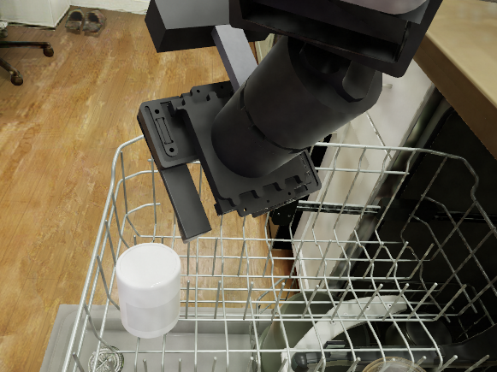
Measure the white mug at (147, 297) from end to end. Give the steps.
Physical size ≈ 12.2 cm
Opposite edges: (147, 242), (147, 338)
Apparent size = 338 − 242 = 96 px
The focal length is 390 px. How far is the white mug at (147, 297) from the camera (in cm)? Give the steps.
Distance = focal length × physical size / apparent size = 390 × 12.2 / 96 = 49.6 cm
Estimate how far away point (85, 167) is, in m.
1.602
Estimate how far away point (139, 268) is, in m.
0.469
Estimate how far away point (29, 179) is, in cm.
150.9
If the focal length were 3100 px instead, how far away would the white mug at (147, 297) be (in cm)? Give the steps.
Distance = focal length × physical size / apparent size = 3100 × 12.2 / 96 = 394.0 cm
